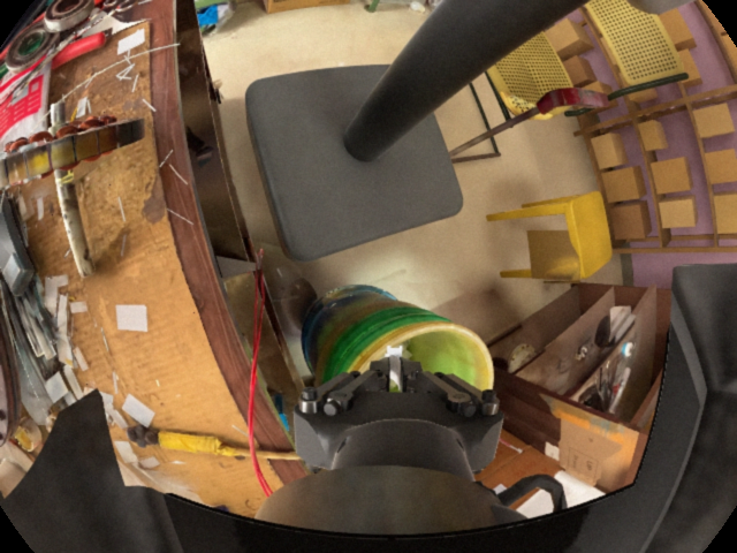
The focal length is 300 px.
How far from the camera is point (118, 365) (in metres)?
0.18

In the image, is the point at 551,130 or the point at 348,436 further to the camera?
the point at 551,130

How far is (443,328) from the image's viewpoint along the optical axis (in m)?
0.42

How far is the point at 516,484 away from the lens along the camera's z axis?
0.234ft

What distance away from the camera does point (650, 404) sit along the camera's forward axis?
19.78 inches

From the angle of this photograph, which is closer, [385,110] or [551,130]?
[385,110]

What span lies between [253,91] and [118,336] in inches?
30.45

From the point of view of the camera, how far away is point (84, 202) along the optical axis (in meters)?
0.16

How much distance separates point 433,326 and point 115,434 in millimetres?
405

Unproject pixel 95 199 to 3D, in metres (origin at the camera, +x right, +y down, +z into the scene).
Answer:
(-0.224, -0.063, 0.167)

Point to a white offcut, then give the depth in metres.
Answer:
[144, 413], 0.183 metres

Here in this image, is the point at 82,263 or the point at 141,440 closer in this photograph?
the point at 82,263

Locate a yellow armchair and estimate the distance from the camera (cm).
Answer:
[530,93], 70.5 cm

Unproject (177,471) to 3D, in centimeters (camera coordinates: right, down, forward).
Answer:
(-17.4, 17.8, 19.2)

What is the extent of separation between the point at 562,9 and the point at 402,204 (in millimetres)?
672

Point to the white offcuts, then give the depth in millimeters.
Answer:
[63, 351], 155 millimeters

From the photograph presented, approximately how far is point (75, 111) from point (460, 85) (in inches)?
20.56

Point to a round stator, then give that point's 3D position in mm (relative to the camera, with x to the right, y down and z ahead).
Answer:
(100, 134), at (-141, -75, 100)

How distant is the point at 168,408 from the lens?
193 mm

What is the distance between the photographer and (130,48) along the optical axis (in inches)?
6.32

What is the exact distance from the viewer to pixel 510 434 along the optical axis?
988 mm
